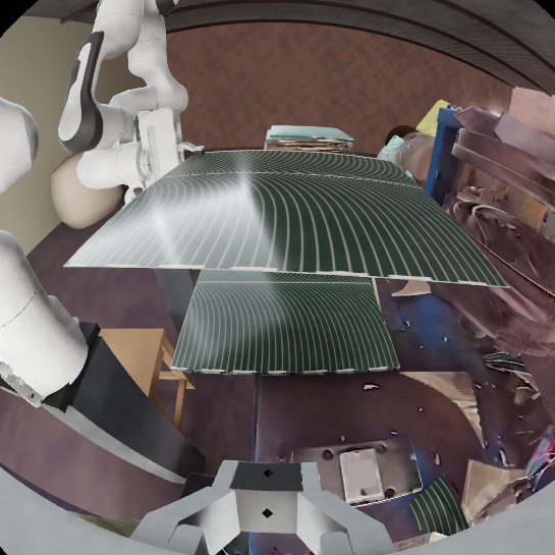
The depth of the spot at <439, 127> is 19 in.
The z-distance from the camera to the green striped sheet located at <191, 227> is 8 in.
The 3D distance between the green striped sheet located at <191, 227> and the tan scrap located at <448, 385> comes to 17 in.
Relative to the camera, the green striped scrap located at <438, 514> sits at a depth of 7 in.
